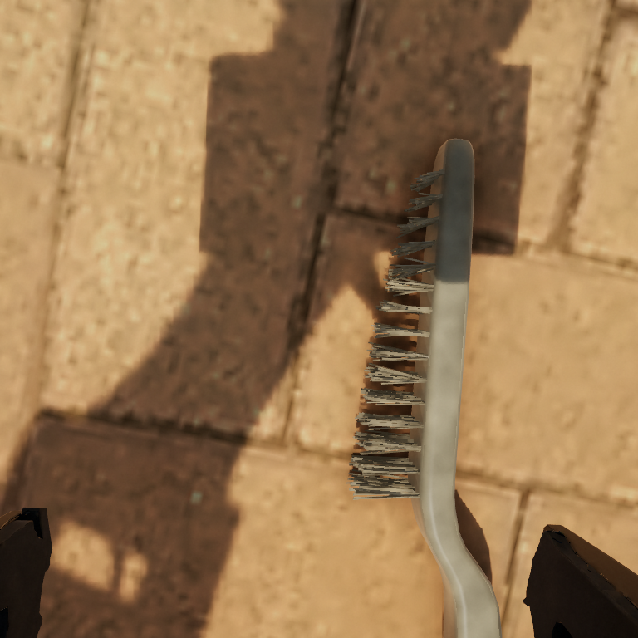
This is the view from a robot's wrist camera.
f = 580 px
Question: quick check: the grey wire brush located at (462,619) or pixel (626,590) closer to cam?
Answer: Should be pixel (626,590).

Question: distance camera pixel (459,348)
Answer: 8.7 inches from the camera.

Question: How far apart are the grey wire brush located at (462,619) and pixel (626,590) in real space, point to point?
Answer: Just about 6.9 inches.

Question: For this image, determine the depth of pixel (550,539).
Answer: The camera is 3.3 inches from pixel (550,539).

